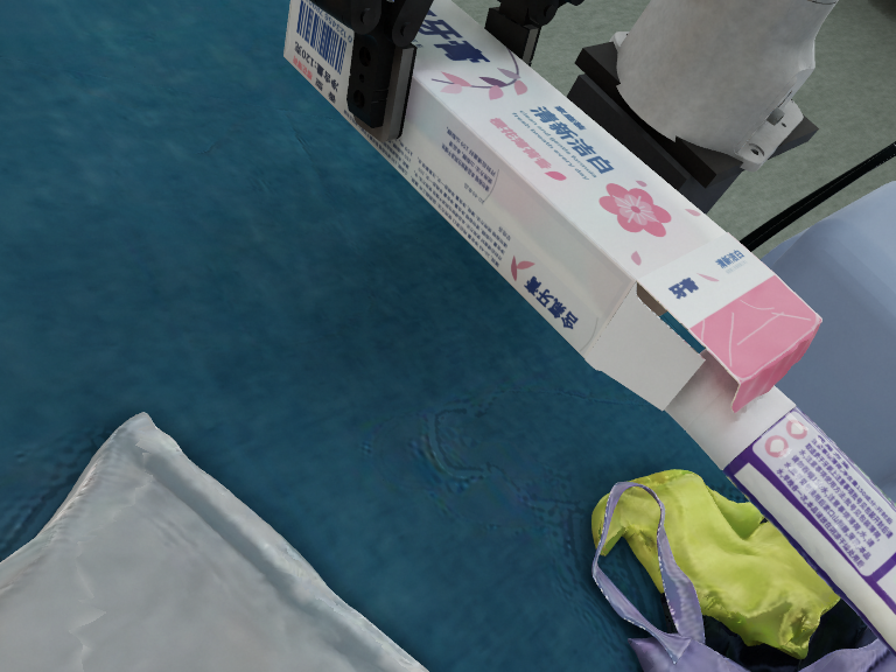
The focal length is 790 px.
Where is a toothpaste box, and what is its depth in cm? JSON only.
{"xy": [636, 254], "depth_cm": 24.9}
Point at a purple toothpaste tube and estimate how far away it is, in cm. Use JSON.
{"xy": [778, 470], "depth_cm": 24.2}
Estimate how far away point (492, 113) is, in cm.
27.9
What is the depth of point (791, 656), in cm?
39.3
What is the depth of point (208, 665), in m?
0.292
